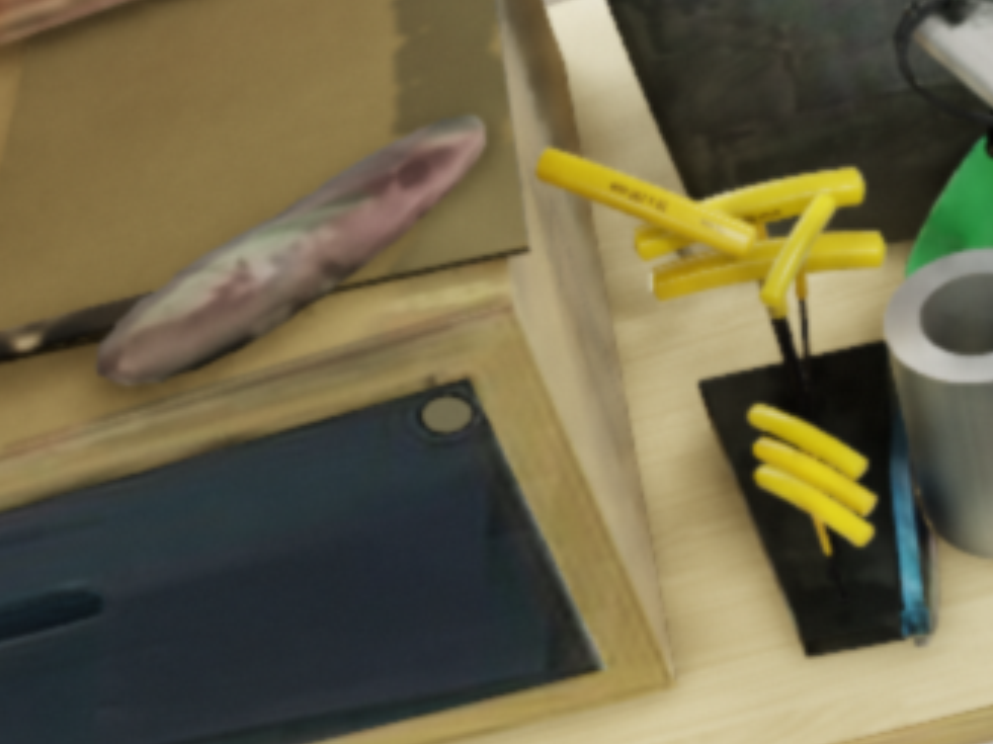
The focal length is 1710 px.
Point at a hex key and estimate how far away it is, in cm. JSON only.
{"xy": [699, 226], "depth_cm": 93.9}
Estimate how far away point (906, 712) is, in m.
0.95
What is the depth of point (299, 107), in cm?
94.1
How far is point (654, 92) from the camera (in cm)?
112.6
